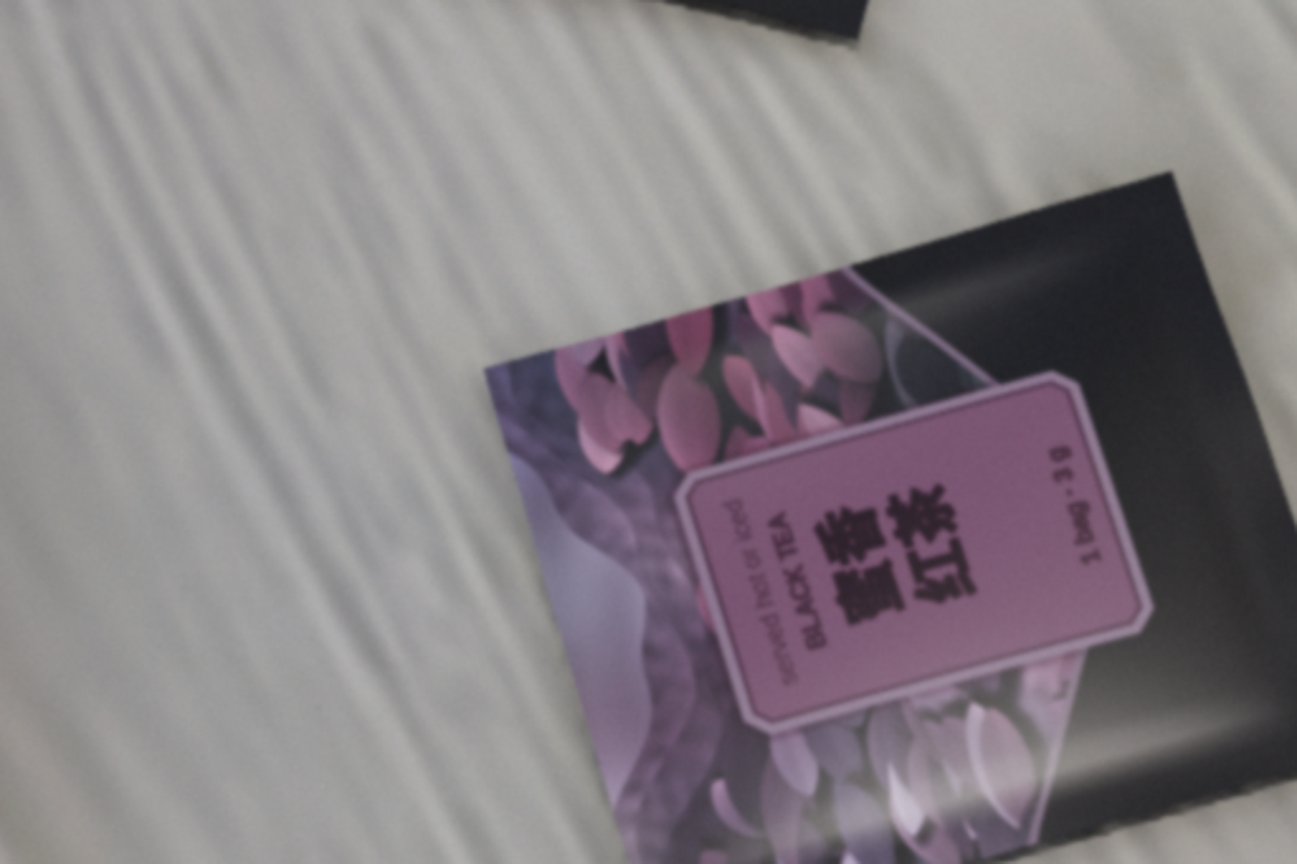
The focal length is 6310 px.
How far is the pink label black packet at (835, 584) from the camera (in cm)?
76.6
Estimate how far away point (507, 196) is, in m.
0.78
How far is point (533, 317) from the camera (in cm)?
77.8
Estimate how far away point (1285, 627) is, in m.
0.76
